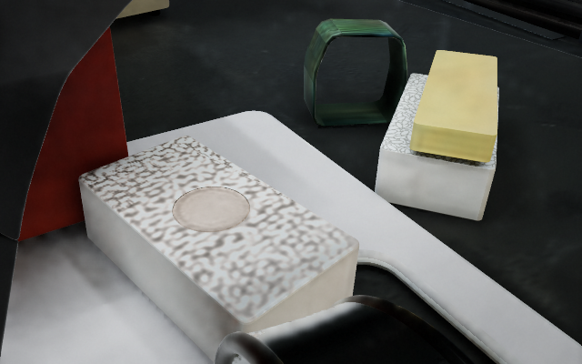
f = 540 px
narrower than 3.2 cm, the green band?
A) Yes
B) No

B) No

Where along the depth axis is the yellow block at <452, 100>, counting from the camera?
A) 3 cm
B) 10 cm
C) 5 cm
D) 18 cm

D) 18 cm

Estimate the distance between the camera and the white block at <195, 235>.
A) 26 cm
B) 54 cm
C) 13 cm

C) 13 cm

